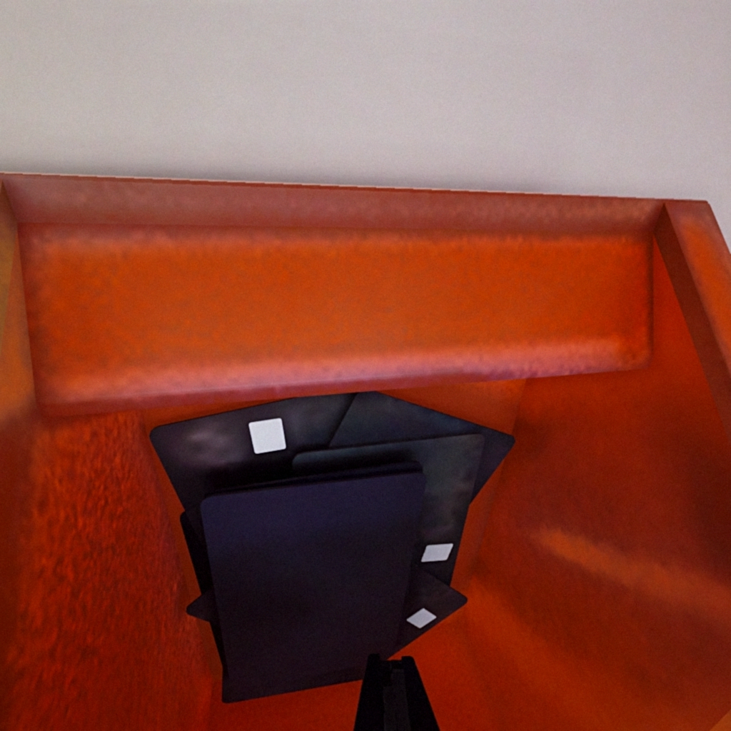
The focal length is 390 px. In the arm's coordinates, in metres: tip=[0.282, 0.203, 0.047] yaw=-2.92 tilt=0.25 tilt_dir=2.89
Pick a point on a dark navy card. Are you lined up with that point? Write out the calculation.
Dark navy card: pixel (327, 596)
Where the gripper would land: (368, 585)
Gap right in the picture ≈ -0.012 m
Gap up in the picture ≈ 0.000 m
Picture right, in the arm's axes = (cos(yaw), sin(yaw)) = (cos(-2.92), sin(-2.92)) = (-0.976, -0.220)
Picture up, in the arm's axes = (-sin(yaw), cos(yaw)) = (0.220, -0.976)
Move = gap right * picture right + gap up * picture up = -0.012 * (-0.976, -0.220) + 0.000 * (0.220, -0.976) = (0.012, 0.003) m
Target = tip + move = (0.282, 0.203) + (0.012, 0.003) = (0.294, 0.206) m
Length of the move = sqrt(0.012^2 + 0.003^2) = 0.012 m
Lined up (within 0.02 m)? 0.012 < 0.02, so yes
